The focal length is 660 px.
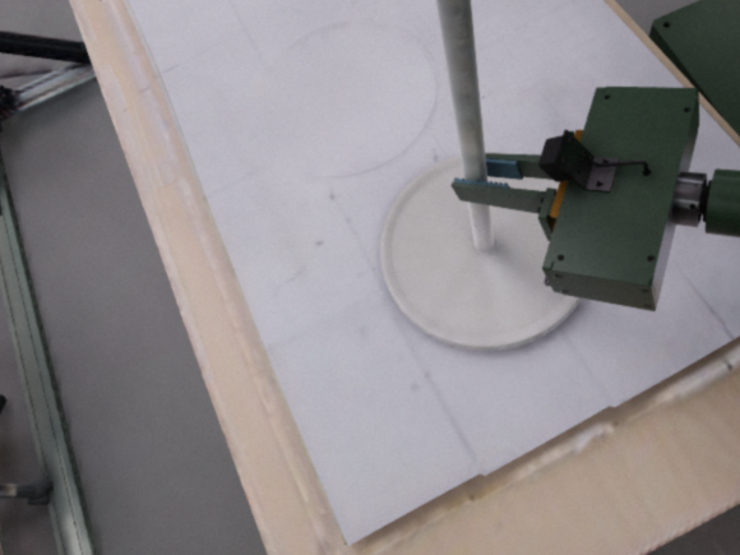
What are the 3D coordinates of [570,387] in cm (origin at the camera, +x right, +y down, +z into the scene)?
(18.1, 9.8, 59.1)

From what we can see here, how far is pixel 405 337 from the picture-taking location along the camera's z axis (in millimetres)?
637

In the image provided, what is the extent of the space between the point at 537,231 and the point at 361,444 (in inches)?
10.37

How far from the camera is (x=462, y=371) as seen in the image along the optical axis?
61.5 cm

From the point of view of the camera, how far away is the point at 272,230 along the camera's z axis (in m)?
0.708

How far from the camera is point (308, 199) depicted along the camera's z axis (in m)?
0.712

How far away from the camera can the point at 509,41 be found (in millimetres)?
735

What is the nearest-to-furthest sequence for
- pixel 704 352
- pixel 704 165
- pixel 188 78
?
pixel 704 352, pixel 704 165, pixel 188 78

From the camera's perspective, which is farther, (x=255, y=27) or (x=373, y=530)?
(x=255, y=27)

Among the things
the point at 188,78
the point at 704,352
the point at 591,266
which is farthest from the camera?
the point at 188,78

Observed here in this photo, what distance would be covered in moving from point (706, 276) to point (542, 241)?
15.0cm

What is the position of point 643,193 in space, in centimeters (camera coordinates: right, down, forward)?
(18.3, -5.6, 43.4)

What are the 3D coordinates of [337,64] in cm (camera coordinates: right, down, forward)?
(-3.8, -25.3, 77.0)

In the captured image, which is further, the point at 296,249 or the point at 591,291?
the point at 296,249

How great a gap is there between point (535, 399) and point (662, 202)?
0.235 m

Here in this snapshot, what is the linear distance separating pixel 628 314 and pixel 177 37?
63.7 centimetres

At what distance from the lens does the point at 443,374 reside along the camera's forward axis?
61.7 centimetres

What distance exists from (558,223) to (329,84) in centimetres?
40.3

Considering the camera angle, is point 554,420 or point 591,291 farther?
point 554,420

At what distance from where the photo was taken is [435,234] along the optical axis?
0.657 metres

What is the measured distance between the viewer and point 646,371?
58.3 cm

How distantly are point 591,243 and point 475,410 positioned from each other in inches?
8.84

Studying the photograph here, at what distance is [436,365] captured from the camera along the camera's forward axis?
62.1 cm
